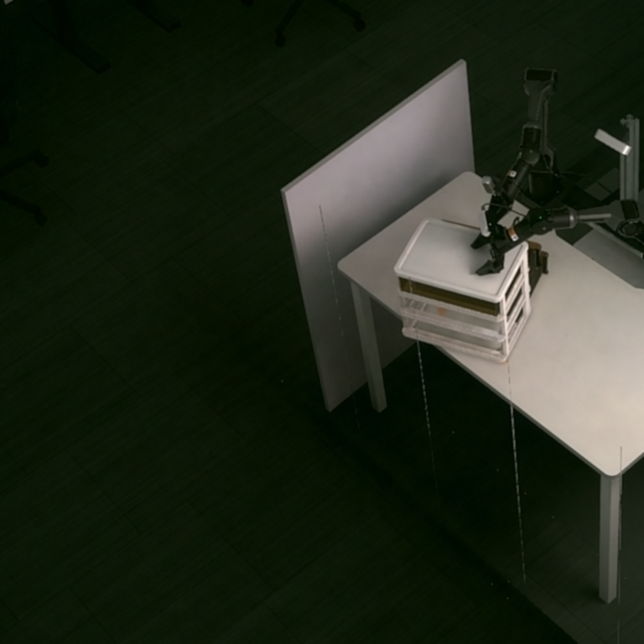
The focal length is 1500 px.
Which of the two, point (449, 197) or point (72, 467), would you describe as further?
point (72, 467)

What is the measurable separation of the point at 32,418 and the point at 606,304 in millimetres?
2211

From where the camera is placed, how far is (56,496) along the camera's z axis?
5.284 m

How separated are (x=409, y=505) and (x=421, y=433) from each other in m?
0.301

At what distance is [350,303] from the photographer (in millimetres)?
5137

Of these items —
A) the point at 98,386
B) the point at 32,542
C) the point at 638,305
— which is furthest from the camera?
the point at 98,386

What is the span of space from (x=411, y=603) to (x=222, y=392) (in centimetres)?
114.2

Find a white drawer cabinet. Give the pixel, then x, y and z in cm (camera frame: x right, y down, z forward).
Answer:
(444, 250), at (36.1, -21.0, 439.5)

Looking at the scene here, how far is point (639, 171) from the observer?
5.967 m

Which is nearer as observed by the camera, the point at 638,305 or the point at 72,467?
the point at 638,305

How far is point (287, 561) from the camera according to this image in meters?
4.984

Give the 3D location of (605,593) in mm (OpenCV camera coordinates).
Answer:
(887, 850, 4691)

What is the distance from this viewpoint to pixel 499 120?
20.580ft

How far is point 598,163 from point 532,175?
13.24 inches

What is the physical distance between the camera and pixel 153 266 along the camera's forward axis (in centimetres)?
597.5

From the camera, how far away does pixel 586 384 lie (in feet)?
14.310

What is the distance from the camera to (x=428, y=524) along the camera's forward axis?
16.424ft

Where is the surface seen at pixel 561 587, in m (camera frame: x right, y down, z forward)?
(0.765, 0.848, 4.785)
